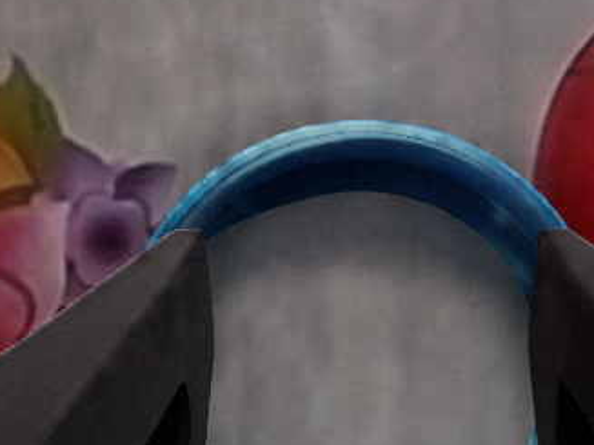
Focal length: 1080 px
Looking through the camera, point (244, 267) is about 13 cm away.
The depth of the blue ring at (273, 173) is 13 cm.
Between point (553, 213) and point (184, 295), the more distant from the lens is point (553, 213).
